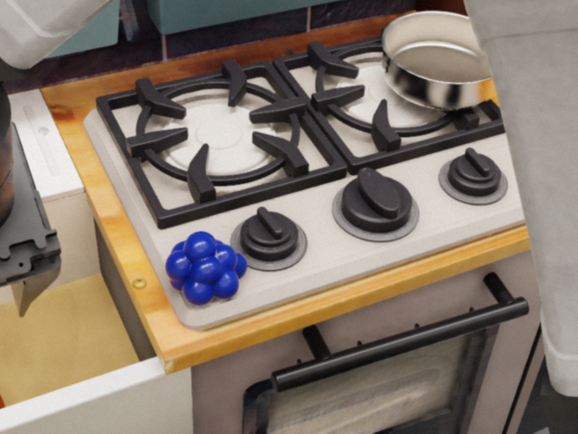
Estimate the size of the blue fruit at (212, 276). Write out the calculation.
Actual size ~ 4.9 cm
Edge pixels: (171, 251), (237, 291)
Apparent size = sqrt((237 - 171)**2 + (291 - 251)**2) = 77 px
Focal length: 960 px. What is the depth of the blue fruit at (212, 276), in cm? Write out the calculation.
Distance from the camera = focal length * actual size / apparent size = 960 * 4.9 / 77 = 61.1 cm
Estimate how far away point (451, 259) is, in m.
0.671
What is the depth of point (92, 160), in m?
0.713
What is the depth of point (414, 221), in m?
0.674
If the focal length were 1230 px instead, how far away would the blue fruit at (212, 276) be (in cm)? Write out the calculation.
Distance from the camera = focal length * actual size / apparent size = 1230 * 4.9 / 77 = 78.3 cm
